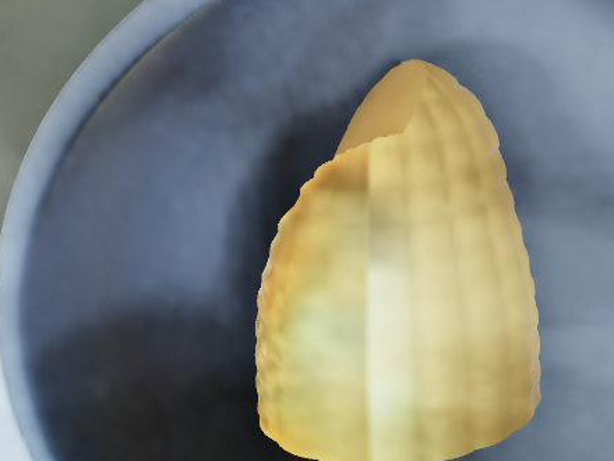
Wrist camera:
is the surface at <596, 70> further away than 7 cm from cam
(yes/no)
Yes.
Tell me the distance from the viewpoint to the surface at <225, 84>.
14.1 cm.
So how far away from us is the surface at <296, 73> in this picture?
14.5 cm.
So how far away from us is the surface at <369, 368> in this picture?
12.5 cm.
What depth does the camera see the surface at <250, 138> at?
15.0 cm.
